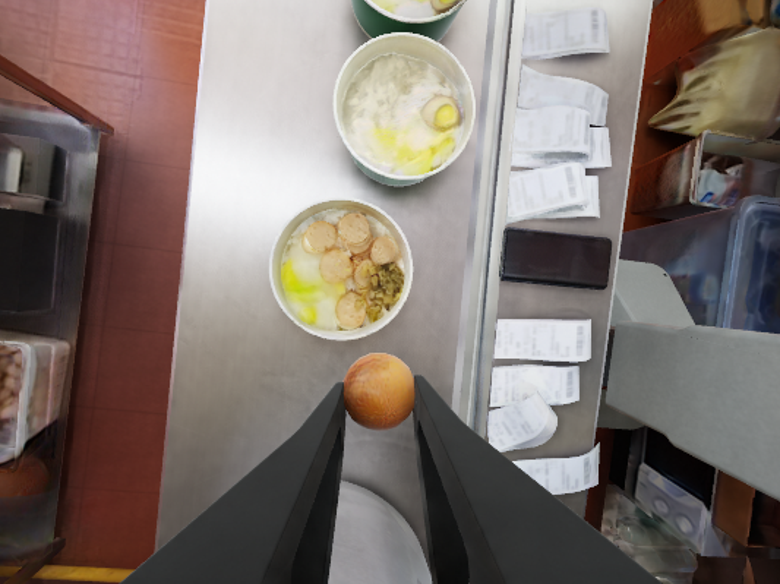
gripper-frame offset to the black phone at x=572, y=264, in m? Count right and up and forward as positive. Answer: (+0.273, -0.076, +0.325)
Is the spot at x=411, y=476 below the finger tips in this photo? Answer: yes
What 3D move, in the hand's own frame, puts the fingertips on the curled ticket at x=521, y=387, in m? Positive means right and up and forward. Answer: (+0.204, -0.237, +0.254)
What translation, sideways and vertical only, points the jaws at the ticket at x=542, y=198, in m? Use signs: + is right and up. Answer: (+0.222, +0.009)
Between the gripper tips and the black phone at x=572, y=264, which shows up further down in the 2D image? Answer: the gripper tips
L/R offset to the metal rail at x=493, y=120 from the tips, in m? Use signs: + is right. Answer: +0.151
